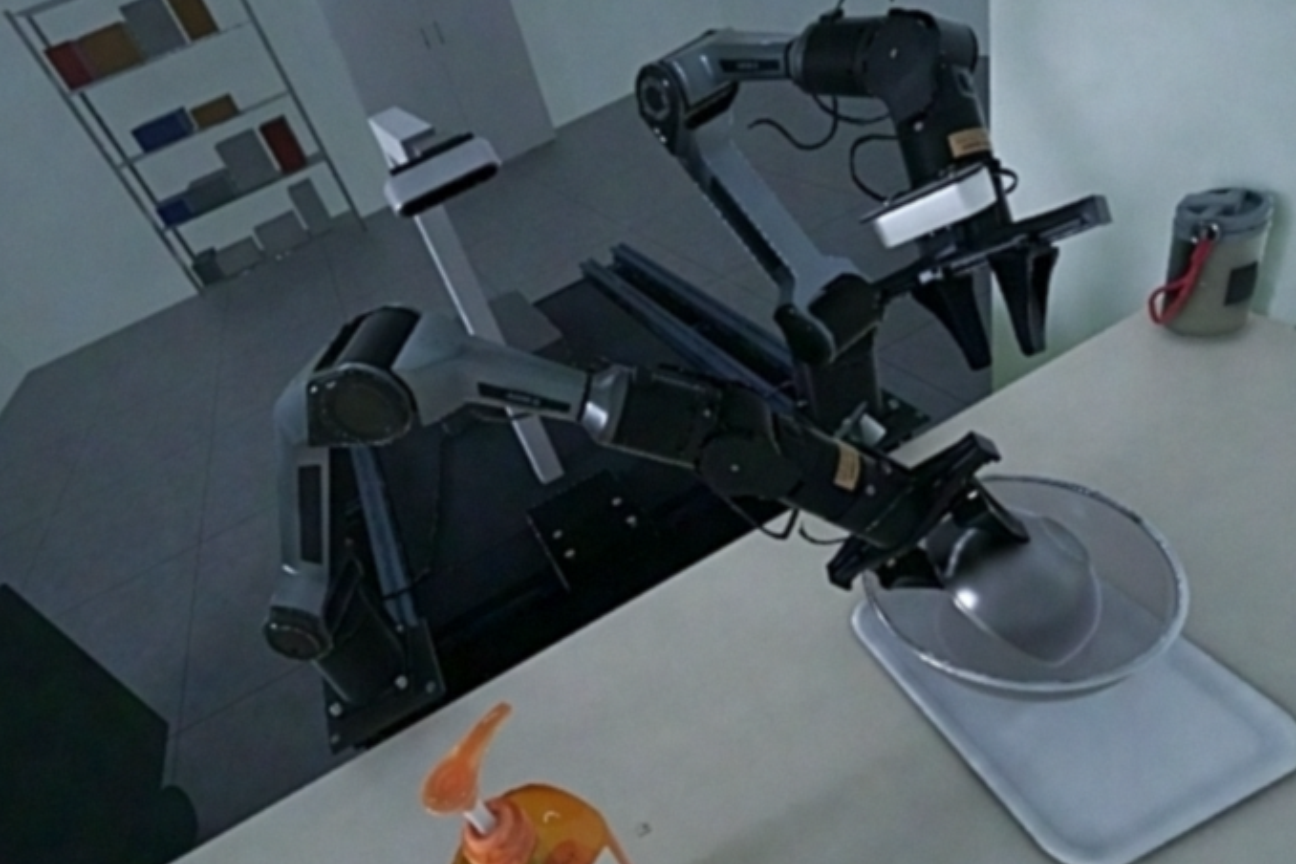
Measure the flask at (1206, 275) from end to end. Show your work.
Physical size ≈ 15.9 cm
Opposite edges: (1192, 338), (1227, 187)
Size in the image = √((1227 - 1192)² + (338 - 187)²) = 155 px
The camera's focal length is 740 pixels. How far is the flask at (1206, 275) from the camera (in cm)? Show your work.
Distance = focal length × physical size / size in the image = 740 × 15.9 / 155 = 75.9 cm
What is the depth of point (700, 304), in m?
1.189
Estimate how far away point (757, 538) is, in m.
0.800
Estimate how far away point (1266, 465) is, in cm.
66.9
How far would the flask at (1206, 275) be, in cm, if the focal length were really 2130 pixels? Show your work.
Distance = focal length × physical size / size in the image = 2130 × 15.9 / 155 = 218.5 cm
